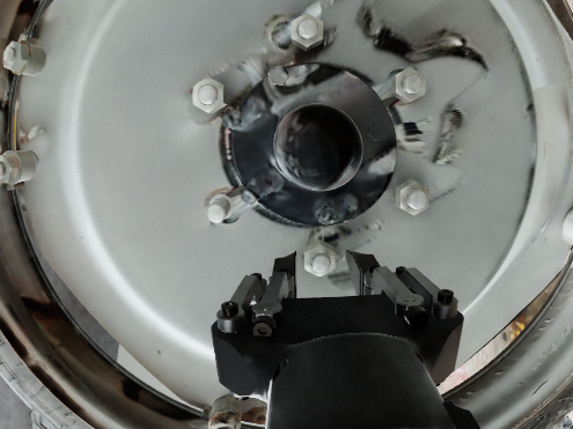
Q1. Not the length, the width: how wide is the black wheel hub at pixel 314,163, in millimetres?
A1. 96

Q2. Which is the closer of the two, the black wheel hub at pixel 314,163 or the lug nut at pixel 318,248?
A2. black wheel hub

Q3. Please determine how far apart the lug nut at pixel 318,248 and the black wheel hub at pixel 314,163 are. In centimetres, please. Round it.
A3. 7

